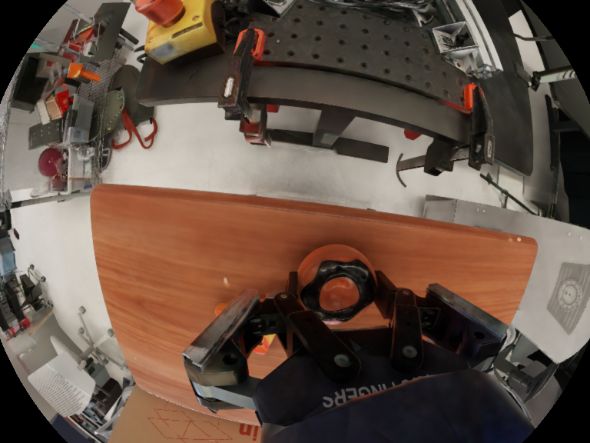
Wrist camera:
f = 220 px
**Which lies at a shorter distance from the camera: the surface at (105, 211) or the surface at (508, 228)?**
surface at (105, 211)

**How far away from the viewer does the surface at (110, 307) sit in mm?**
201

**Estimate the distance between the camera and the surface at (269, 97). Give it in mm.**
198

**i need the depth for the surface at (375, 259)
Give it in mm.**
177

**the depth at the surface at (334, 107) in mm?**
201

